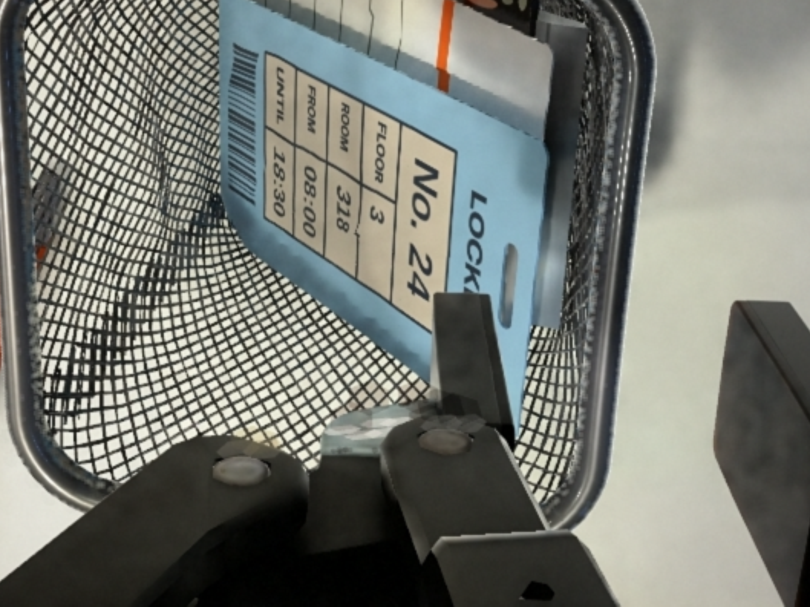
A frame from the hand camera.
the blue card located at (x=297, y=166) forward distance from tips along the gripper's pointing direction: 113 mm
fingertip plane to the mesh basket located at (x=587, y=457): 32 mm
the spot at (x=608, y=278) forward offset from the jaw tips along the gripper's pointing direction: 34 mm
the mesh basket located at (x=587, y=457) vert. offset from the gripper axis, wrist cam: Down 30 mm
the blue card located at (x=297, y=166) L/R of the jaws: Left
